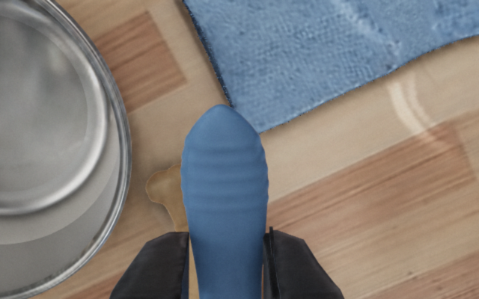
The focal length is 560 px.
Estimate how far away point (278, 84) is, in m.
0.21
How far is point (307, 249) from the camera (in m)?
0.14
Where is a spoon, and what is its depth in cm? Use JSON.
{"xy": [235, 254], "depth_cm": 15.6}
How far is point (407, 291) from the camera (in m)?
0.25
